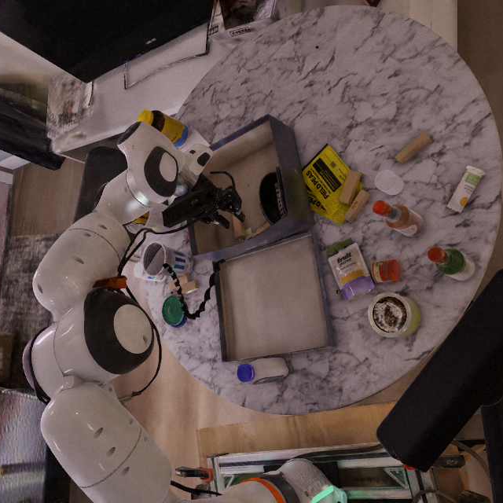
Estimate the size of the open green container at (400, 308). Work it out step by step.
True size ~ 10.1 cm
Edges: (368, 314), (420, 314)
Apparent size = 420 - 368 = 52 px
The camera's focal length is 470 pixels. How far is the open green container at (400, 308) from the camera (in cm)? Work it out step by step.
Depth = focal length * true size / apparent size = 470 * 10.1 / 52 = 91.3 cm
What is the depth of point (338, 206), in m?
1.111
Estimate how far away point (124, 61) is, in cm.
194.1
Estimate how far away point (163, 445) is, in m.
2.364
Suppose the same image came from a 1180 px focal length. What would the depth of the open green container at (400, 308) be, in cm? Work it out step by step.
Depth = focal length * true size / apparent size = 1180 * 10.1 / 52 = 229.2 cm
